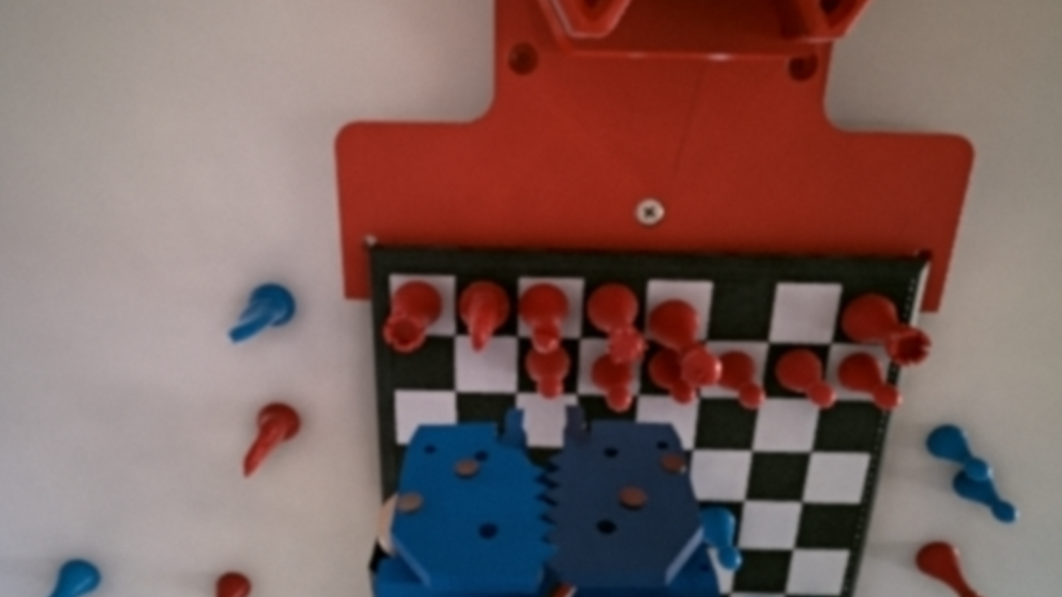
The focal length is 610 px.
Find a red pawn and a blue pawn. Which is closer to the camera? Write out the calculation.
Red pawn: at (237, 588), depth ≈ 25.8 cm
Blue pawn: at (713, 530), depth ≈ 22.4 cm
Comparison: 22.4 < 25.8
Answer: blue pawn
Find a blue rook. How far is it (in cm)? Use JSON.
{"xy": [75, 580], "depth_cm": 25.5}
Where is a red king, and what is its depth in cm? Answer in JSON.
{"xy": [663, 319], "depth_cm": 20.2}
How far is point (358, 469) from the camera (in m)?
0.247
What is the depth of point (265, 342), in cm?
23.1
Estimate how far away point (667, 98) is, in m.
0.196
